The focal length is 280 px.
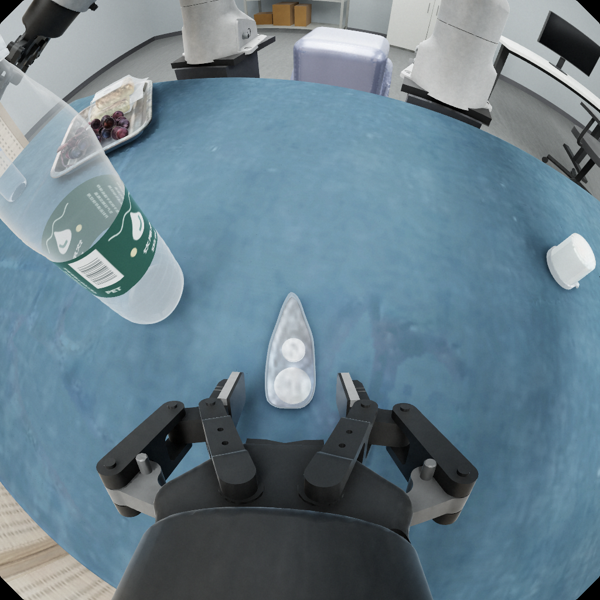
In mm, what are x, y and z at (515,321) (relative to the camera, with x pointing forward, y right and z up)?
(213, 207, -20)

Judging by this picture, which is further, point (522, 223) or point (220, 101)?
point (220, 101)

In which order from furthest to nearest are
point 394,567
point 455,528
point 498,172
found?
1. point 498,172
2. point 455,528
3. point 394,567

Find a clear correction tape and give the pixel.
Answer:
(290, 388)

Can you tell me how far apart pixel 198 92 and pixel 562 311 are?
61.4 centimetres

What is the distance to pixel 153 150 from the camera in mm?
304

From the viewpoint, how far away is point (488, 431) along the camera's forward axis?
177 mm

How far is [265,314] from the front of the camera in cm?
21.7

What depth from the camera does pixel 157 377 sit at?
0.644 feet

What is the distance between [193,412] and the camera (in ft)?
0.408

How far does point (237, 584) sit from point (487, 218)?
348mm

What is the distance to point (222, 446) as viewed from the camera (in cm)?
8.8

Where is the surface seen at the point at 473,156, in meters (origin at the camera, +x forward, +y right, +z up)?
(0.304, 0.242, 0.200)

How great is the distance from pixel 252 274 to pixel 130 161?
25.8 cm

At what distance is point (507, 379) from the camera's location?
0.193 metres

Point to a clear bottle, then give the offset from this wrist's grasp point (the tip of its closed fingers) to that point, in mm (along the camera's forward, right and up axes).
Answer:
(44, 201), offset (-93, -99, 95)

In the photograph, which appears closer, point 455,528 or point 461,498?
point 461,498

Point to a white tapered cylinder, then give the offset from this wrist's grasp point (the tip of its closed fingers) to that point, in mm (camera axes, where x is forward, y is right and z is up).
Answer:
(578,262), offset (25, 305, 95)

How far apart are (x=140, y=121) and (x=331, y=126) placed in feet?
1.002

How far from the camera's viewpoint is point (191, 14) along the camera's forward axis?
1.029 feet
